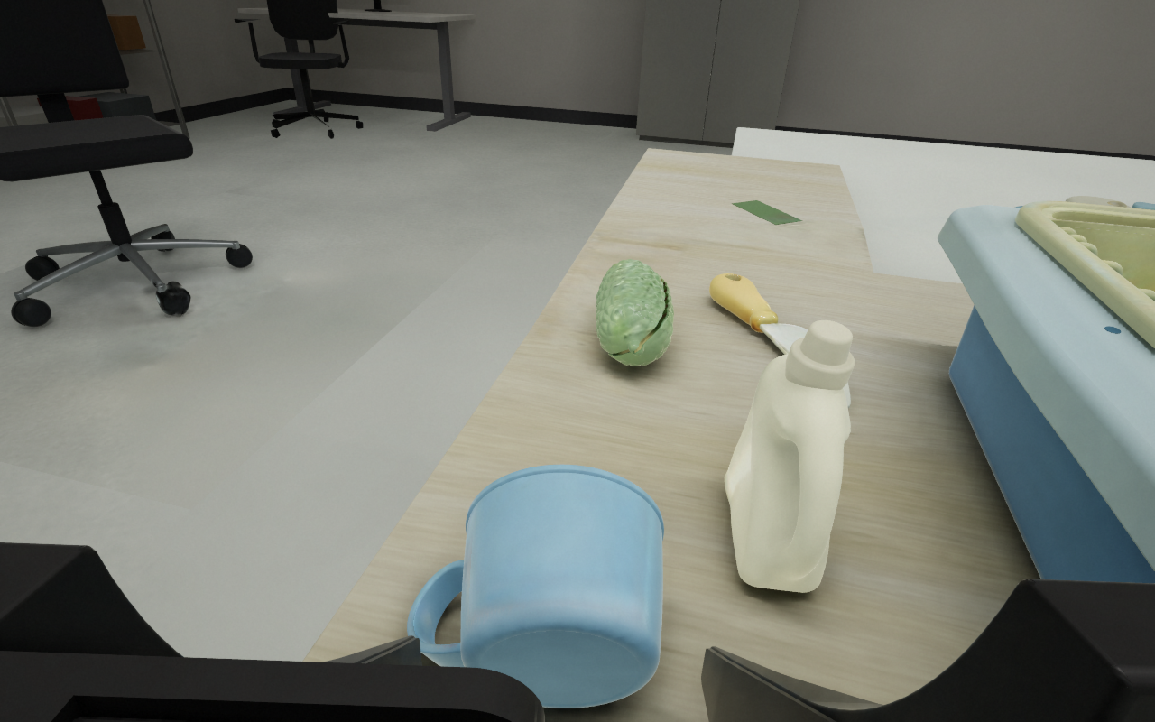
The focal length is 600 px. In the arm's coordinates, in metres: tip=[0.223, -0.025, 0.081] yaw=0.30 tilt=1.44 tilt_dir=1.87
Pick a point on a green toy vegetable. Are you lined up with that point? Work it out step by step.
Green toy vegetable: pixel (643, 323)
Going straight down, the gripper lands at: (561, 690)
Offset right in the image ≈ 0.032 m
Offset up in the image ≈ 0.169 m
Image right, in the arm's axes = (cos(yaw), sin(yaw)) = (cos(0.30), sin(0.30)) = (0.955, 0.296)
Image up, in the arm's axes = (-sin(yaw), cos(yaw)) = (-0.296, 0.955)
Move = offset right · image right + offset up · image up = 0.032 · (0.955, 0.296) + 0.169 · (-0.296, 0.955) = (-0.019, 0.171) m
Goal = tip + move = (0.223, -0.025) + (-0.019, 0.171) = (0.204, 0.146) m
Length of the move = √((-0.019)² + 0.171²) = 0.172 m
Lined up (within 0.02 m)? 0.172 ≥ 0.02, so no
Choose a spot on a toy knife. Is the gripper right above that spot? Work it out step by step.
Toy knife: pixel (741, 296)
Going straight down, the gripper lands at: (561, 690)
Offset right in the image ≈ 0.098 m
Offset up in the image ≈ 0.240 m
Image right, in the arm's axes = (cos(yaw), sin(yaw)) = (cos(0.30), sin(0.30)) = (0.955, 0.296)
Image up, in the arm's axes = (-sin(yaw), cos(yaw)) = (-0.296, 0.955)
Move = offset right · image right + offset up · image up = 0.098 · (0.955, 0.296) + 0.240 · (-0.296, 0.955) = (0.023, 0.258) m
Goal = tip + move = (0.223, -0.025) + (0.023, 0.258) = (0.246, 0.233) m
Length of the move = √(0.023² + 0.258²) = 0.259 m
Lined up (within 0.02 m)? 0.259 ≥ 0.02, so no
